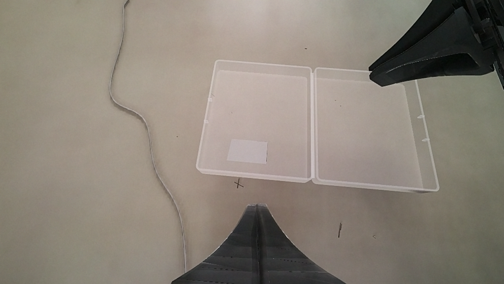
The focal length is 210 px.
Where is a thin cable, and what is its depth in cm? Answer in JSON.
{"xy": [150, 145], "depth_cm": 22.1}
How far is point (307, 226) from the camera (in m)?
0.199
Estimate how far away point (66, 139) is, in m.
0.225
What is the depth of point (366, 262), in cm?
19.0
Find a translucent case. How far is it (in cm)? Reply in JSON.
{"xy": [359, 140], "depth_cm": 18.6}
